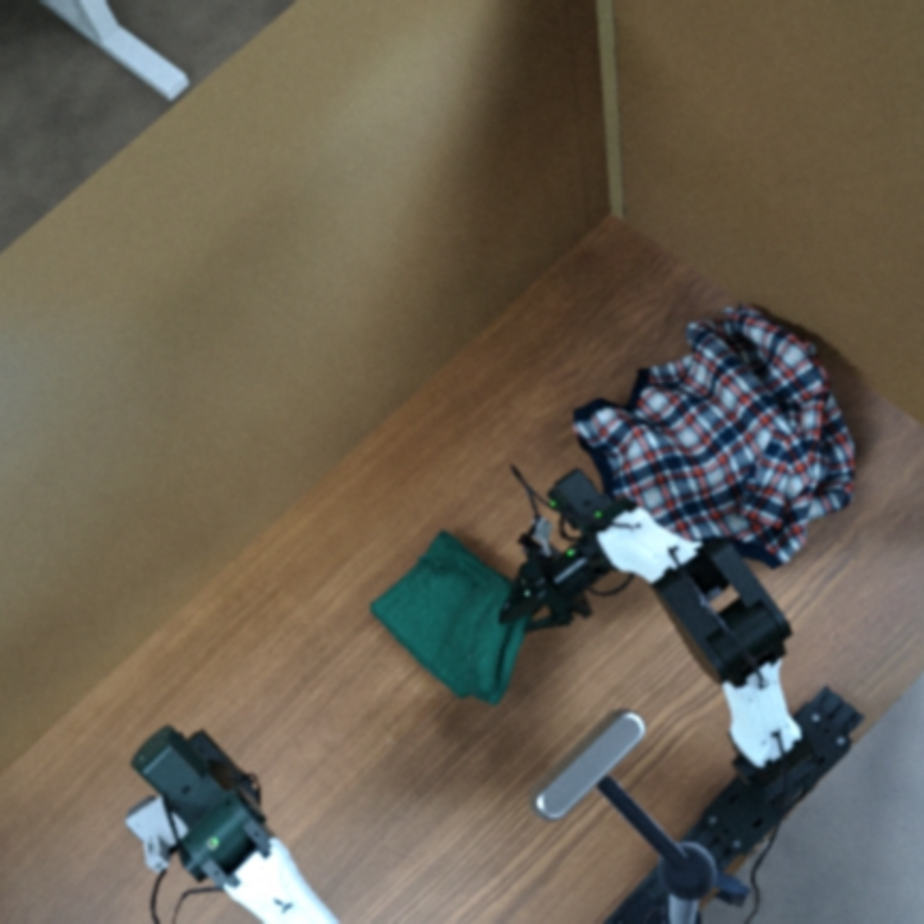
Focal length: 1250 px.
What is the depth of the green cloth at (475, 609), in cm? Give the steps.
True span ≈ 17.8 cm
Edge pixels: (421, 666), (507, 577)
Span in the image = √((507 - 421)² + (666 - 577)²) = 124 px
Distance = focal length · true span / span in the image = 1250 · 17.8 / 124 = 179.4 cm
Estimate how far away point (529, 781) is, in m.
1.668
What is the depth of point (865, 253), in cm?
155.4
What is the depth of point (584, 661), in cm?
171.8
